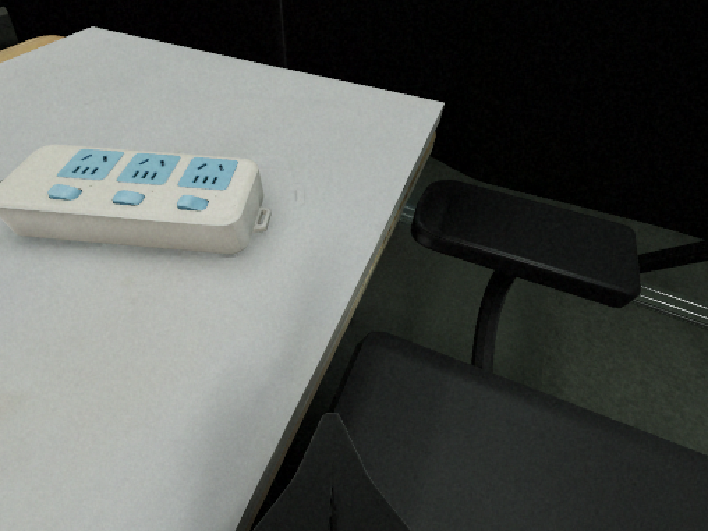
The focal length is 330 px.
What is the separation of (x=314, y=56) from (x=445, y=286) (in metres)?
0.809

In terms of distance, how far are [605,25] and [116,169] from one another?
1.219 metres

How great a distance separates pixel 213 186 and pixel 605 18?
1.180m

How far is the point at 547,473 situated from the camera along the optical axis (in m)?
0.330

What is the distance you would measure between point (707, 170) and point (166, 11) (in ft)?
6.075

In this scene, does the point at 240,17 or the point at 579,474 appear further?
the point at 240,17

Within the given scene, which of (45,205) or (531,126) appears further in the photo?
(531,126)

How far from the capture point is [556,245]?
1.182ft

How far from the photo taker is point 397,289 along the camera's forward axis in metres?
1.016

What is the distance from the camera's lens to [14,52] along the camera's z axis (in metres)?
0.448

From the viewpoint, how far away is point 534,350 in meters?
0.920

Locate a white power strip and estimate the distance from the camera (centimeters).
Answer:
(126, 206), 20.1 centimeters

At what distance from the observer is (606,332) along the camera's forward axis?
0.979 meters

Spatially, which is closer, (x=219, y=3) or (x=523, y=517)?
(x=523, y=517)

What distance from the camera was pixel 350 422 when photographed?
0.342 metres

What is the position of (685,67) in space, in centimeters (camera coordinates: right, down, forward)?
(83.8, -49.2, 98.3)

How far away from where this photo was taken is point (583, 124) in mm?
1140

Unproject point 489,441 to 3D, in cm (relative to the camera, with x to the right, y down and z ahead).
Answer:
(13.8, 18.7, 34.5)
